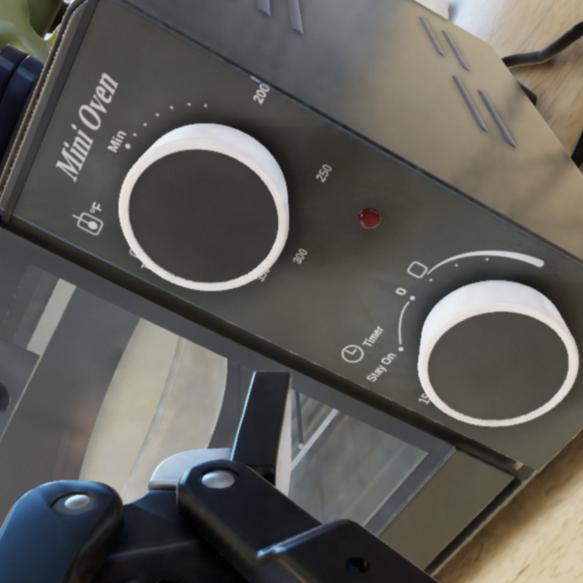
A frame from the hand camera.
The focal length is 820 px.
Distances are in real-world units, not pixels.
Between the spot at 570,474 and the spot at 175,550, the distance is 21 cm.
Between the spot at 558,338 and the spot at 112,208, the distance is 12 cm.
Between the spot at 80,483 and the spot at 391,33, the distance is 25 cm.
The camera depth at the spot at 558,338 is 21 cm.
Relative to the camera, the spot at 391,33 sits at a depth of 31 cm.
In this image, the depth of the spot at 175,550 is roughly 11 cm.
